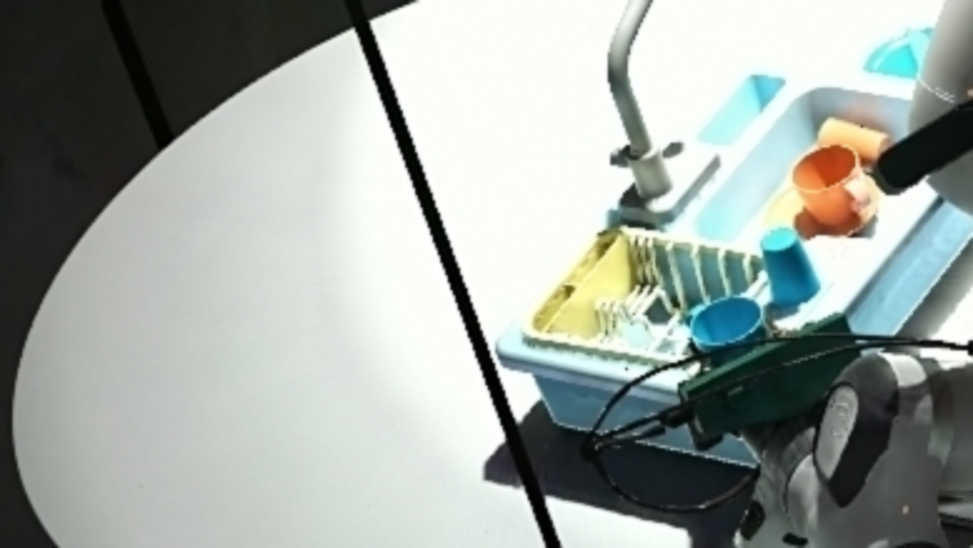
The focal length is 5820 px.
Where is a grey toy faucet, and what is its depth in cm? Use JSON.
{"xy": [661, 203], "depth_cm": 465.9}
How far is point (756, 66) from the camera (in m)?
4.80
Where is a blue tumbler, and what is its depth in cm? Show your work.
Position in the image: (781, 248)
Opposite edges: (780, 228), (799, 305)
Apparent size = √((799 − 780)² + (305 − 228)²) = 79 px
Actual size ≈ 6.2 cm
Depth = focal length × actual size ÷ apparent size = 5820 × 6.2 ÷ 79 = 456.8 cm
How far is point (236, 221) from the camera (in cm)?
498.9
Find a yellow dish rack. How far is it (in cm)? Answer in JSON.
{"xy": [609, 276], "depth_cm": 464.8}
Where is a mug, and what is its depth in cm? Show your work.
Position in the image: (834, 191)
Opposite edges: (815, 150), (850, 220)
Apparent size = √((850 − 815)² + (220 − 150)²) = 78 px
Actual size ≈ 6.6 cm
Depth = focal length × actual size ÷ apparent size = 5820 × 6.6 ÷ 78 = 492.5 cm
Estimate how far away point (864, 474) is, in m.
4.21
